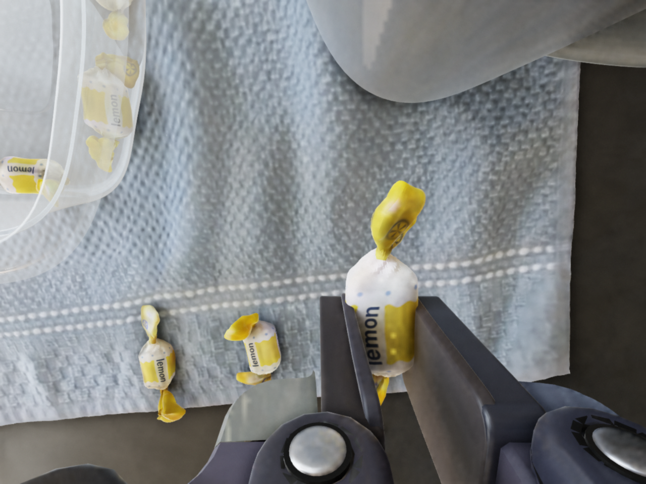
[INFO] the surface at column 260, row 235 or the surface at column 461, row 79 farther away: the surface at column 260, row 235
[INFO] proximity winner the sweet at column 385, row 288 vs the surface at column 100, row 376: the sweet at column 385, row 288
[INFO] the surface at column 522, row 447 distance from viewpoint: 3.2 centimetres
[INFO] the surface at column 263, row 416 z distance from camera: 3.7 centimetres
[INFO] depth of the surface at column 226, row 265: 14.6 centimetres
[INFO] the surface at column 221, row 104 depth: 13.0 centimetres
